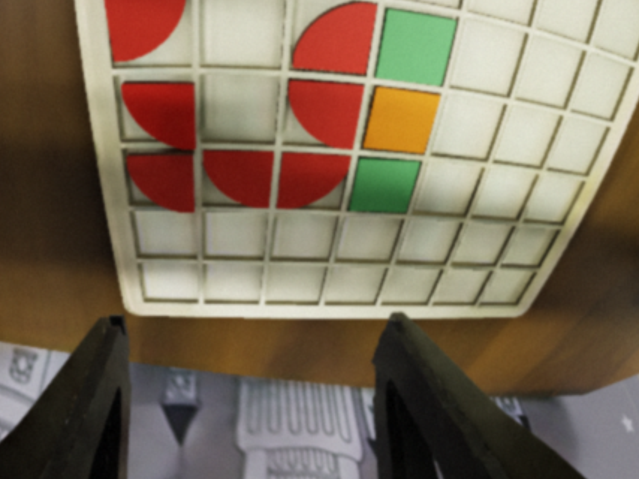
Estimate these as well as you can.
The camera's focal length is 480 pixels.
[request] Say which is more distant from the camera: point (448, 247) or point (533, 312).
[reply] Point (533, 312).
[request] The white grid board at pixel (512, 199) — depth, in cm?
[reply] 20.9 cm.
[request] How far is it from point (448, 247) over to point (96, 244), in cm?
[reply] 16.0 cm.
